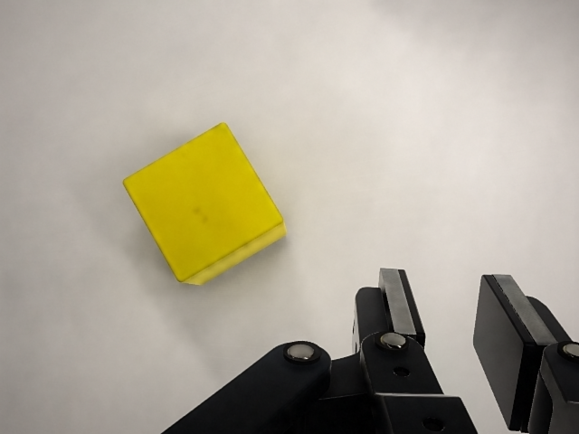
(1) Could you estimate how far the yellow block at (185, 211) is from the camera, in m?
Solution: 0.247 m
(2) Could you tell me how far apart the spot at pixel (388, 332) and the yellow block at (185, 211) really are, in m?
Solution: 0.142 m
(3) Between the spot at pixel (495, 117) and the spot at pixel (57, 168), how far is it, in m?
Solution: 0.217 m
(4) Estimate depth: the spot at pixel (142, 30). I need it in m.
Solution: 0.311 m
